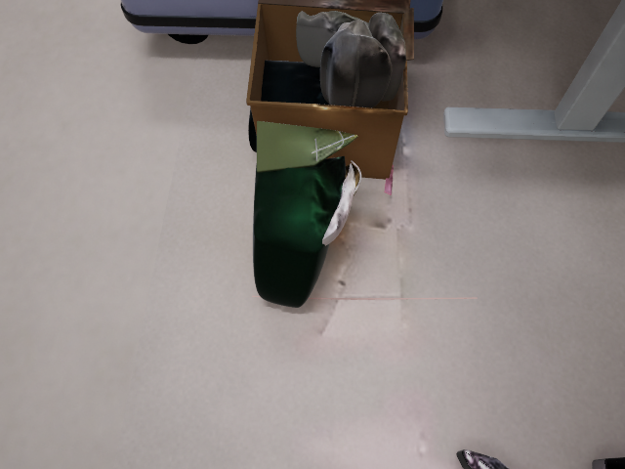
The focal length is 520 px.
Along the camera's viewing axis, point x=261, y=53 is 1068 millimetres out.
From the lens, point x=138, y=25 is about 1201 millimetres away.
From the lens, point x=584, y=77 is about 1031 millimetres away.
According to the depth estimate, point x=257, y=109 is 968 millimetres from the camera.
